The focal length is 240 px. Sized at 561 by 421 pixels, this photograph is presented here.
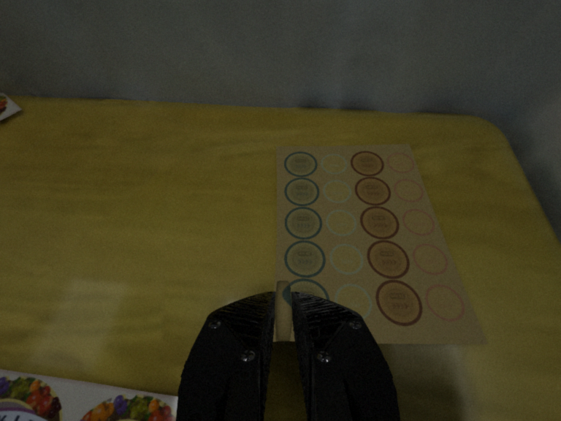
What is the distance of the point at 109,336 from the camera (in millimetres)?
149

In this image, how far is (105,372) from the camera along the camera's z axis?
0.139 metres

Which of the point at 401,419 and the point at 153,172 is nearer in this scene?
the point at 401,419

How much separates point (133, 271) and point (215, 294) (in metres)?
0.061

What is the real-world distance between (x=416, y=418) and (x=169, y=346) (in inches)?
5.52

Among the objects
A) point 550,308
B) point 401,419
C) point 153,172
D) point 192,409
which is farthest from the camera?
point 153,172

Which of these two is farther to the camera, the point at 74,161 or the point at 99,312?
the point at 74,161

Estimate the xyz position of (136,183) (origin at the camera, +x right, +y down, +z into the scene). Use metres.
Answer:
(-0.123, -0.023, 0.208)

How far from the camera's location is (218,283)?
163 millimetres

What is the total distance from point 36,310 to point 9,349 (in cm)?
2.2

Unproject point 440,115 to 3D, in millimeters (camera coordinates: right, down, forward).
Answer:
(158, -93, 239)

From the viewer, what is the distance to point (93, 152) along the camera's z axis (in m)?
0.228

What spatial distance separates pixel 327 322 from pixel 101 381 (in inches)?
5.33

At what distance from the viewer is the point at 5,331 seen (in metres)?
0.152

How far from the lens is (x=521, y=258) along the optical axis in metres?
0.165

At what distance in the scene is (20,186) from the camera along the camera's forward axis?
0.688ft

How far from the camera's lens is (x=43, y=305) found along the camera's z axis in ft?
0.522
